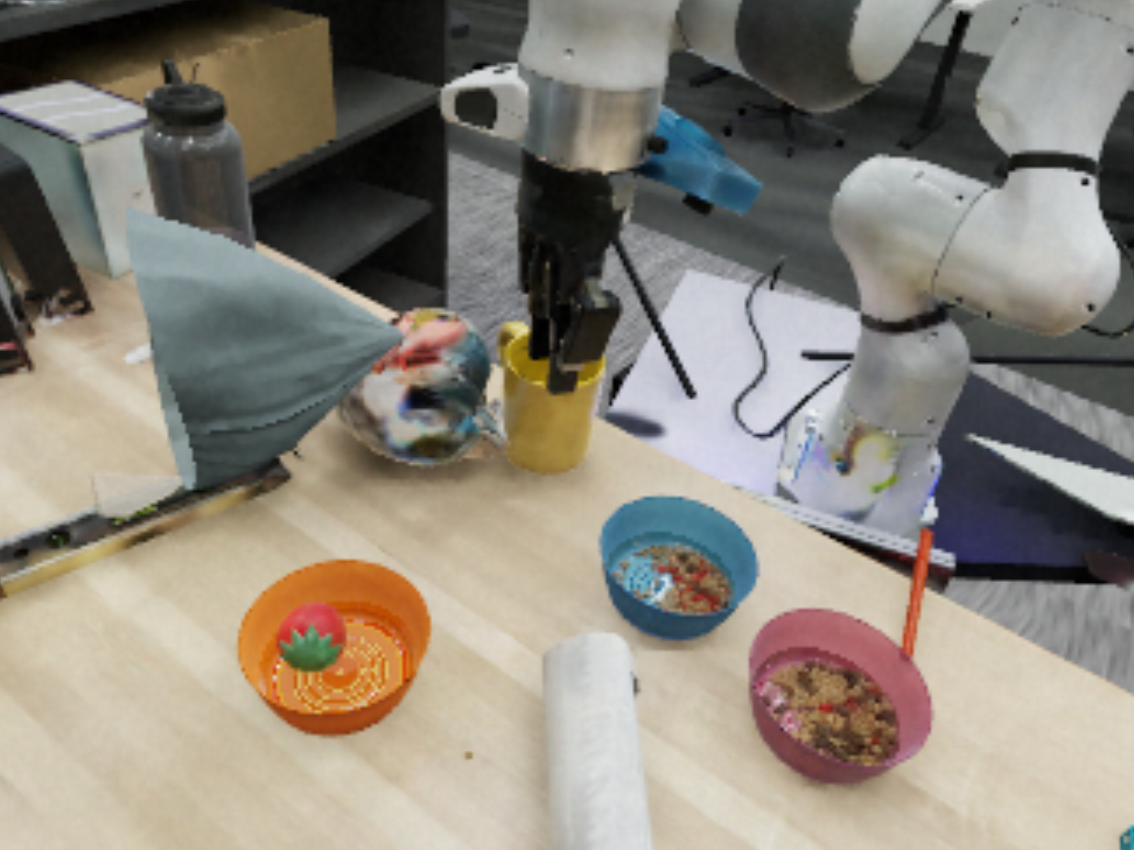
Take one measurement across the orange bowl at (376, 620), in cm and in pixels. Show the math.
Real span ≈ 12.2 cm
Opposite edges: (270, 709), (402, 577)
Span in pixels = √((402 − 270)² + (709 − 577)²) = 187 px
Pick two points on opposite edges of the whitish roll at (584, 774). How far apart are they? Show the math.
Real span ≈ 5.4 cm
Opposite edges: (550, 776), (643, 771)
Span in pixels = √((643 − 550)² + (776 − 771)²) = 93 px
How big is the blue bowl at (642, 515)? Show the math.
Real span ≈ 12.2 cm
Opposite edges: (616, 507), (727, 619)
Span in pixels = √((727 − 616)² + (619 − 507)²) = 158 px
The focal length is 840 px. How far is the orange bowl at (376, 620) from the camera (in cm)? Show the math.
Depth = focal length × real span / span in pixels = 840 × 12.2 / 187 = 54.8 cm
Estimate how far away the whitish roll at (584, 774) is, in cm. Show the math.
Depth = focal length × real span / span in pixels = 840 × 5.4 / 93 = 48.8 cm
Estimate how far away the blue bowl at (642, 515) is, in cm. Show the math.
Depth = focal length × real span / span in pixels = 840 × 12.2 / 158 = 64.9 cm
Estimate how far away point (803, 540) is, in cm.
71.5
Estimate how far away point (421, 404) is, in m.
0.68
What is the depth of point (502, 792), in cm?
51.3
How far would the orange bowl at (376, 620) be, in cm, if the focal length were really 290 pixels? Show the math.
Depth = focal length × real span / span in pixels = 290 × 12.2 / 187 = 18.9 cm
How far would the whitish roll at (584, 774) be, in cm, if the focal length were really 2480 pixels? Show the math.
Depth = focal length × real span / span in pixels = 2480 × 5.4 / 93 = 144.0 cm
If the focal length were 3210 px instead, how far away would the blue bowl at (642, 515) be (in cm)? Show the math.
Depth = focal length × real span / span in pixels = 3210 × 12.2 / 158 = 247.9 cm
